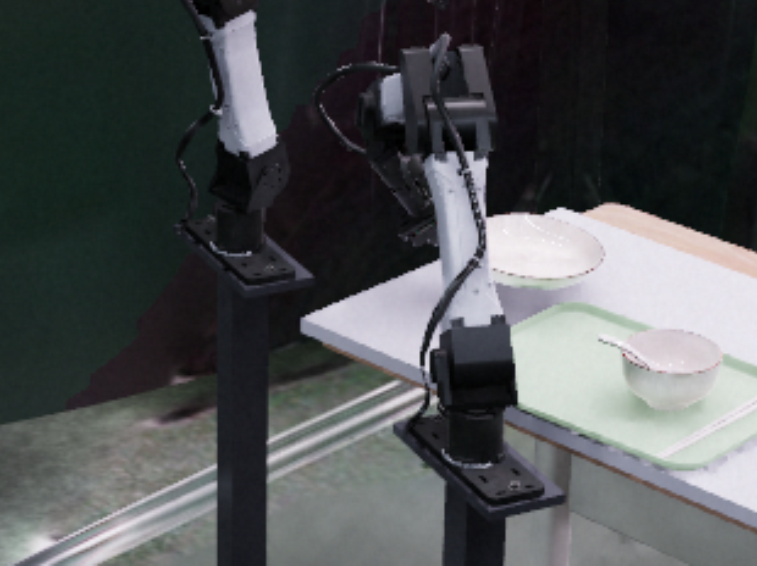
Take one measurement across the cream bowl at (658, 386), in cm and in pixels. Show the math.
Actual size ≈ 11.0 cm
Opposite edges: (623, 370), (720, 370)
Size in the image = 720 - 623 = 97 px
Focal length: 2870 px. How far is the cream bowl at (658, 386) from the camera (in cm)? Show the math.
Depth = focal length × actual size / size in the image = 2870 × 11.0 / 97 = 325.5 cm
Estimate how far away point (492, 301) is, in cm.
311.9
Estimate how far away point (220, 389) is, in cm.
374.2
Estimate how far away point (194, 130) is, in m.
3.583
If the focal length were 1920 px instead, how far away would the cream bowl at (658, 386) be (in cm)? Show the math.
Depth = focal length × actual size / size in the image = 1920 × 11.0 / 97 = 217.7 cm
